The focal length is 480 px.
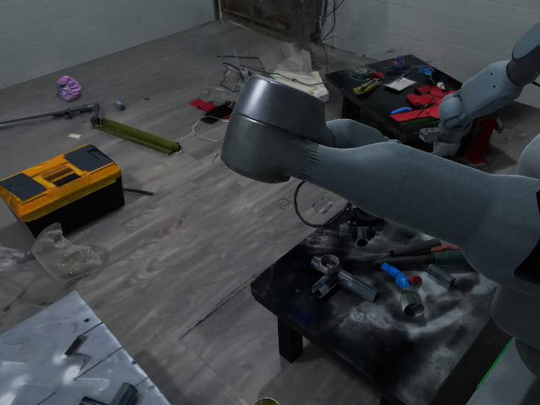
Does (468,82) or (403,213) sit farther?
(468,82)

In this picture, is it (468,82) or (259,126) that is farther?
(468,82)

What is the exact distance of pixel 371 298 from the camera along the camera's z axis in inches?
40.99

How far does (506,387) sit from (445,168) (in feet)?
1.960

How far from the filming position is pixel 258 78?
522mm

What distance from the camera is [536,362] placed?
2.549ft

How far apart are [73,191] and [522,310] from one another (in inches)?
54.48

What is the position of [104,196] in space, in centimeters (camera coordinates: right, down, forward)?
(-59.3, -2.1, 172.0)

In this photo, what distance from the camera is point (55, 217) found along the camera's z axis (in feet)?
5.294

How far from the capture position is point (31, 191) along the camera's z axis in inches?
61.83

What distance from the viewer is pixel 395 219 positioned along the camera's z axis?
532mm

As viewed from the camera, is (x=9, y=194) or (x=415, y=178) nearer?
(x=415, y=178)

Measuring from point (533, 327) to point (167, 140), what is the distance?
1.675 m

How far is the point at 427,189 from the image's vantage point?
0.502 m

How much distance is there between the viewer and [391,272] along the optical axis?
109.6 cm

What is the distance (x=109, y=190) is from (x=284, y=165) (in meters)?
1.336

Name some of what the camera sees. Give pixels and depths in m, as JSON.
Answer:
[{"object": "black toolbox", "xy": [74, 194], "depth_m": 1.621}]

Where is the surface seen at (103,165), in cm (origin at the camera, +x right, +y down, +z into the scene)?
(-58.2, -13.1, 168.0)
